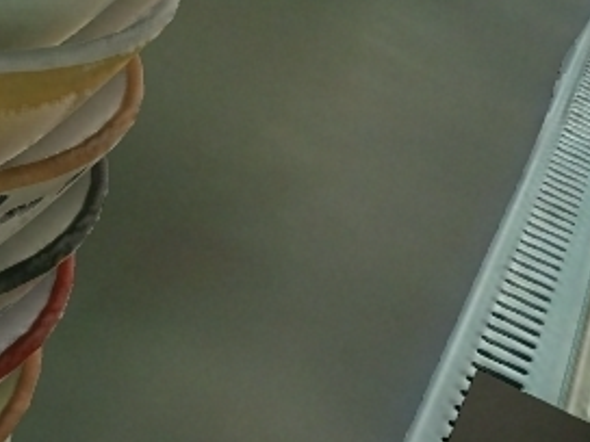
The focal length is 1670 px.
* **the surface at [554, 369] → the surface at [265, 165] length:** 13.8 cm.
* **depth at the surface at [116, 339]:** 46.4 cm.
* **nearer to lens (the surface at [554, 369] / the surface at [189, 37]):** The surface at [554, 369].
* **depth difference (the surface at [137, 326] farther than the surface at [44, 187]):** 25.5 cm.
